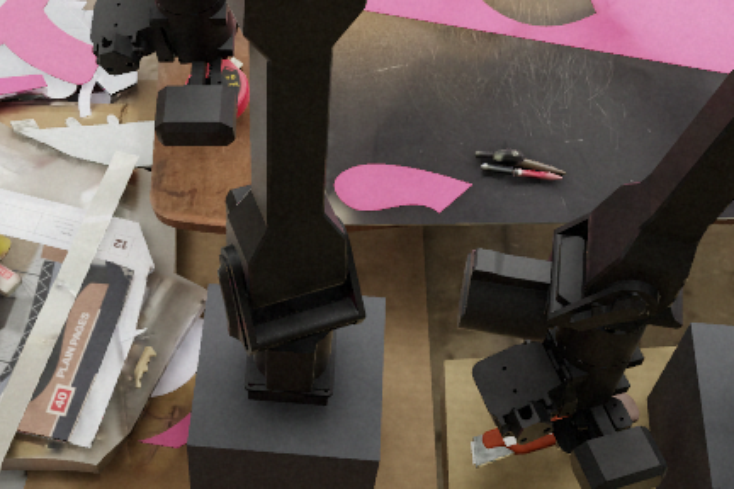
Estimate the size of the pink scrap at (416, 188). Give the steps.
True size: about 11.0 cm
Opposite edges: (334, 185), (465, 191)
Size in pixels = sqrt((465 - 334)^2 + (191 - 185)^2) = 131 px
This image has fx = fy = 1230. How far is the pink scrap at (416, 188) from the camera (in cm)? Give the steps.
Depth = focal length * true size / size in pixels = 1230 * 11.0 / 131 = 103.3 cm
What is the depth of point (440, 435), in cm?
108.3
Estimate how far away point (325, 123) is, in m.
0.717
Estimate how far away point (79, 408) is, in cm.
101.8
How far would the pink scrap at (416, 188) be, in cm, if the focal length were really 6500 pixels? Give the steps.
Depth = focal length * true size / size in pixels = 6500 * 11.0 / 131 = 545.8 cm
